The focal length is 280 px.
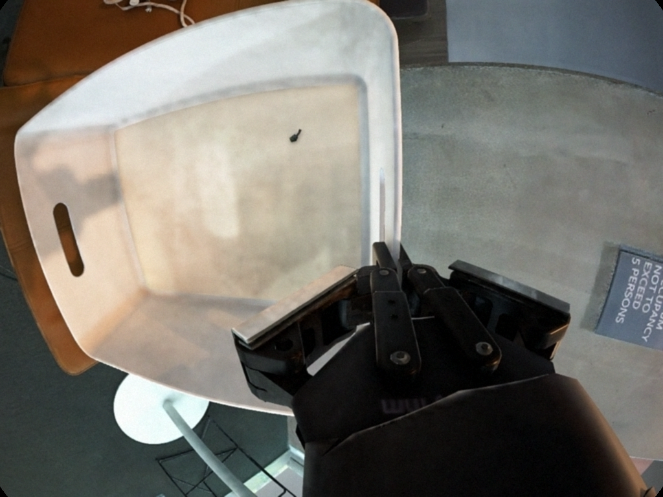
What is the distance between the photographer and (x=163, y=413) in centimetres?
112.8

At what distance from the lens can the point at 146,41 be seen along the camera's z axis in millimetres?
290

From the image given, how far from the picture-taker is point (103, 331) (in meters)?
0.290

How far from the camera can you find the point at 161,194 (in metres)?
0.315

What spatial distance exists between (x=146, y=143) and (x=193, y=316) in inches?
9.30

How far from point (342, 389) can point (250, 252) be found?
11.08 inches

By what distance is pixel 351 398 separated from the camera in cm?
6.5

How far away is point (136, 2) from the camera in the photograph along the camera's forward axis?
9.22 inches

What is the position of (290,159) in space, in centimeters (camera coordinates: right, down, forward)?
(-4.3, -9.2, 27.9)

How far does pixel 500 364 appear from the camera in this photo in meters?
0.069

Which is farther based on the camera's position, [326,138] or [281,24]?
[326,138]

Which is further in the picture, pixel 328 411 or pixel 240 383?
pixel 240 383

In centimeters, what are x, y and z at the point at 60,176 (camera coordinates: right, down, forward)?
(-33.0, -8.8, 22.1)

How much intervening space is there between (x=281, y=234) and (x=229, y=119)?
143 mm

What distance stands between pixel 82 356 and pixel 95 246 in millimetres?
192

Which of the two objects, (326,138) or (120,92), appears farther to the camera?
(326,138)

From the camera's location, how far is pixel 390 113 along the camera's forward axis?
0.122 meters
